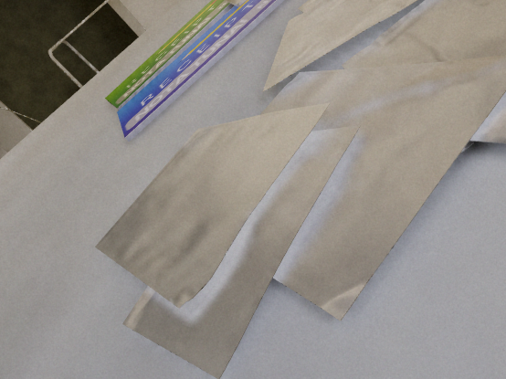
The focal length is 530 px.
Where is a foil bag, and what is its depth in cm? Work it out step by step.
Position in the image: (205, 179)
Edges: (138, 279), (286, 109)
Apparent size = √((286 − 138)² + (279 − 109)²) = 225 px
Physical size ≈ 7.9 cm
Distance = focal length × physical size ÷ apparent size = 530 × 7.9 ÷ 225 = 18.6 cm
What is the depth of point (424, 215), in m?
0.120
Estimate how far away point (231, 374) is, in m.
0.123
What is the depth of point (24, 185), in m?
0.480
